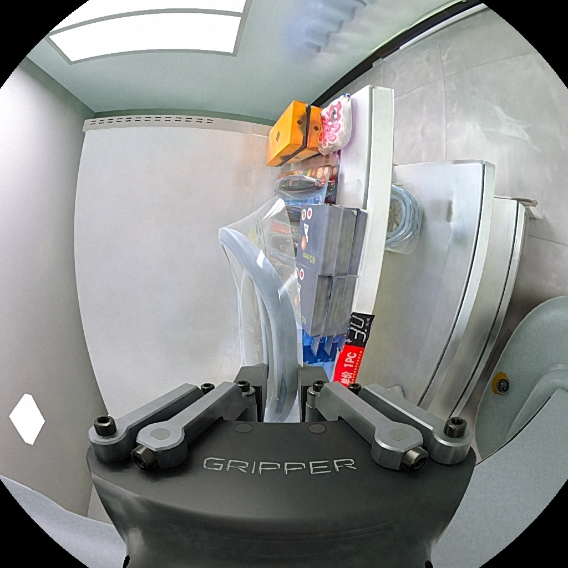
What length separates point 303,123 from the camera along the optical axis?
335mm

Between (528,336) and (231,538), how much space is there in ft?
2.236

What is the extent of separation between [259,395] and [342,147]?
33.6 cm

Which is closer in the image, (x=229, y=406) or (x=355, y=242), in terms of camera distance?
(x=229, y=406)

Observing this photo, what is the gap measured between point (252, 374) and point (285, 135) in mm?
394

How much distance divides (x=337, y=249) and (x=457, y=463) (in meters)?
0.248

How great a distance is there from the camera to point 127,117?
1.224 ft

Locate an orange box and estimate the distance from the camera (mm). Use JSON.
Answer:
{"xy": [294, 136], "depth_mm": 337}

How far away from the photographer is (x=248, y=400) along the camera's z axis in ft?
0.260

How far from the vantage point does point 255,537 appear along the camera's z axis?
0.066ft

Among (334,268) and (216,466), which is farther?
(334,268)

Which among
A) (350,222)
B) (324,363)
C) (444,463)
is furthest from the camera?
(324,363)

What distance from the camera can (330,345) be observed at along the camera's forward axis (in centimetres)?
31.2

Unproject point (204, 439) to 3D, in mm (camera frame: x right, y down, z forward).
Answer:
(-20, 39, 49)

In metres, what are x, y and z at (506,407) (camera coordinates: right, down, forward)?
(0.572, 0.318, 0.358)

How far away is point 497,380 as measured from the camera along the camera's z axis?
40.4 cm

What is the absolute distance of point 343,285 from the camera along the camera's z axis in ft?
0.933

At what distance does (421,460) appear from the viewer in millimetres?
33

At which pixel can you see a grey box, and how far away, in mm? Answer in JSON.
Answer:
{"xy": [349, 227], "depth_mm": 262}
